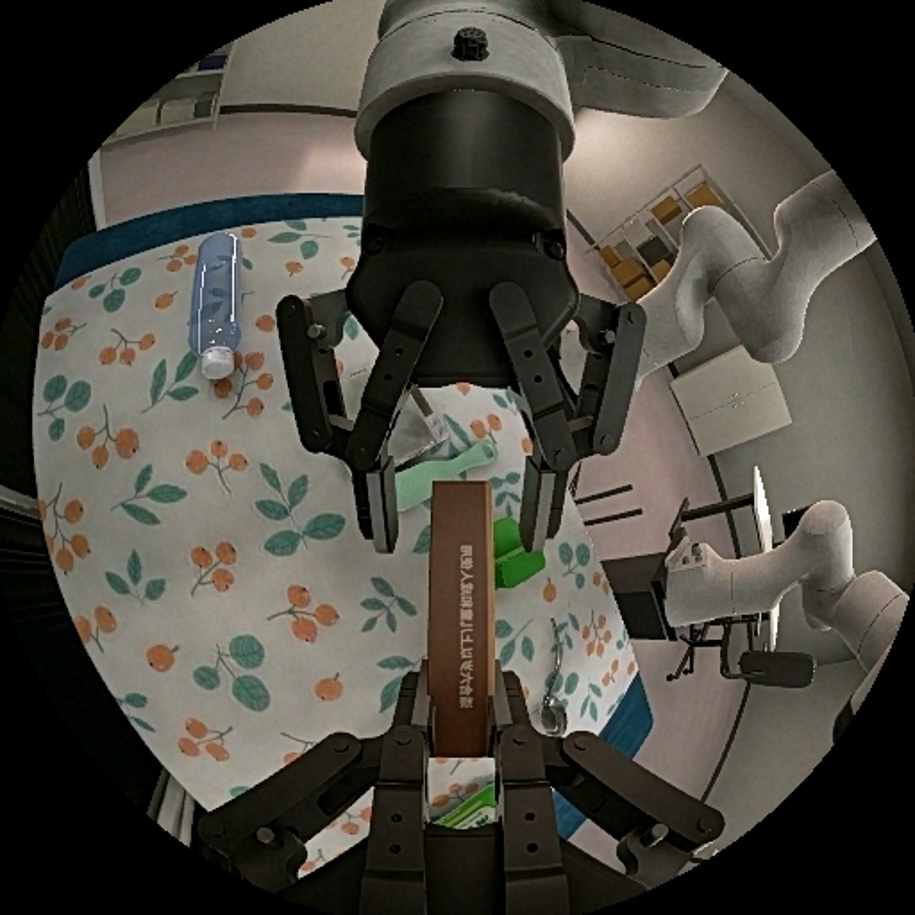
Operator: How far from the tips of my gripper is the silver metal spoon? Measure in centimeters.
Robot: ~33.1 cm
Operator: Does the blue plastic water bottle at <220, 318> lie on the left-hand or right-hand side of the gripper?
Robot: left
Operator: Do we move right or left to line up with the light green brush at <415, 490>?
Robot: left
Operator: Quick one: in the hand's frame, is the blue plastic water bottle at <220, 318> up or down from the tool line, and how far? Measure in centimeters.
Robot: up by 20.0 cm
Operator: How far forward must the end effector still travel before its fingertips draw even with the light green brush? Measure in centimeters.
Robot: ~20.0 cm
